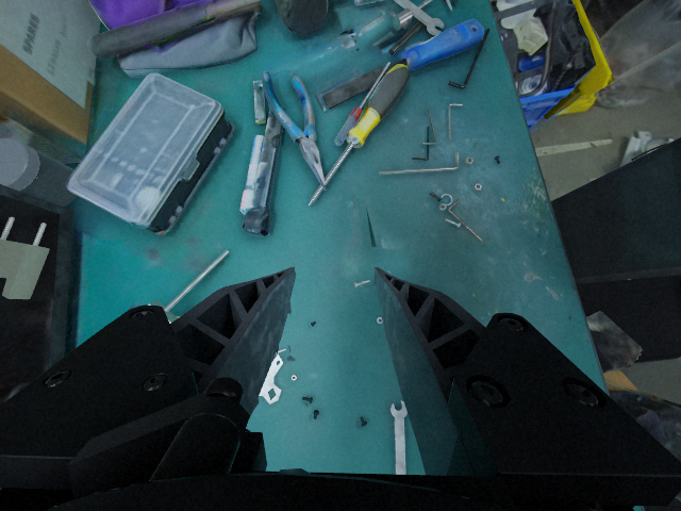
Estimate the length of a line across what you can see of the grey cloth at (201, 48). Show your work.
True size: about 17.6 cm
Endpoints: (129, 77), (255, 27)
Size in the image = sqrt((255 - 129)^2 + (77 - 27)^2) = 136 px
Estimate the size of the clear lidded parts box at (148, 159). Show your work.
True size: about 15.4 cm
Endpoints: (112, 214), (195, 90)
Size in the image = sqrt((195 - 112)^2 + (214 - 90)^2) = 149 px
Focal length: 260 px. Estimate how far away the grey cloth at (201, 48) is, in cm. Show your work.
Distance = focal length * true size / size in the image = 260 * 17.6 / 136 = 33.6 cm
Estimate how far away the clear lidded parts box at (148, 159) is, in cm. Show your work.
Distance = focal length * true size / size in the image = 260 * 15.4 / 149 = 26.9 cm
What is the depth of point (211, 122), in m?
0.280
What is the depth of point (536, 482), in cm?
3.1
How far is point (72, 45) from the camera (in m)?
0.319
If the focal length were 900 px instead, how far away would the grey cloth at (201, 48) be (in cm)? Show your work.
Distance = focal length * true size / size in the image = 900 * 17.6 / 136 = 116.5 cm
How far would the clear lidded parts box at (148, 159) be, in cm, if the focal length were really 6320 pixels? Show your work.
Distance = focal length * true size / size in the image = 6320 * 15.4 / 149 = 653.2 cm
